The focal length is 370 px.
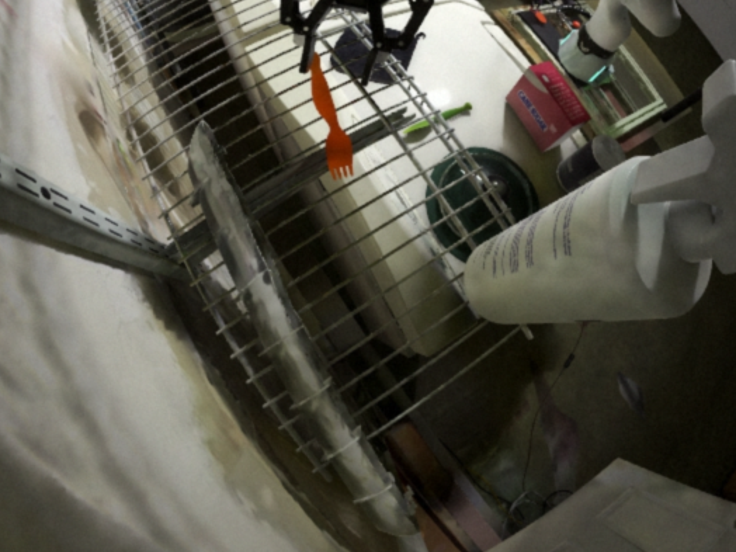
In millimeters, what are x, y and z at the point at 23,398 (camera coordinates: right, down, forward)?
(-138, 48, 93)

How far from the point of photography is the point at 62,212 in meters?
0.159

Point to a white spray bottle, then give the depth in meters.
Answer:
[587,249], 0.144 meters

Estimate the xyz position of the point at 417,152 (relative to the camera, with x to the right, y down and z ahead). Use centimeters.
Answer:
(9.3, -23.7, 66.8)

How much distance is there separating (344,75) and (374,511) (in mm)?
745

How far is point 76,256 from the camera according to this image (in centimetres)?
18.5

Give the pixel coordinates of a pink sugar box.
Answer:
(549,104)

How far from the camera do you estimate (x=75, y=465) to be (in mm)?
101

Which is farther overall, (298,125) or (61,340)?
(298,125)

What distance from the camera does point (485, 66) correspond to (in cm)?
71.2

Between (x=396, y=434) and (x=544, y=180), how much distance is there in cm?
105.3

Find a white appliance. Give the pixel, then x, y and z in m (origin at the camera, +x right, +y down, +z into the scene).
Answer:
[513, 56], at (0.351, -0.546, 0.742)

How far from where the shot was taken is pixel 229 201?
286 mm

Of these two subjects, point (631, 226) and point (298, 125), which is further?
point (298, 125)

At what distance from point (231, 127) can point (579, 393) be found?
7.043 ft

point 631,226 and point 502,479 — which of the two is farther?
point 502,479

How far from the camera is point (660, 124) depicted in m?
0.906

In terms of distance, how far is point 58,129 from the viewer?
21.3 cm

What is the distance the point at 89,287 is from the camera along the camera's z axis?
0.186 metres

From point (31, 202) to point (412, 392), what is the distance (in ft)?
4.957
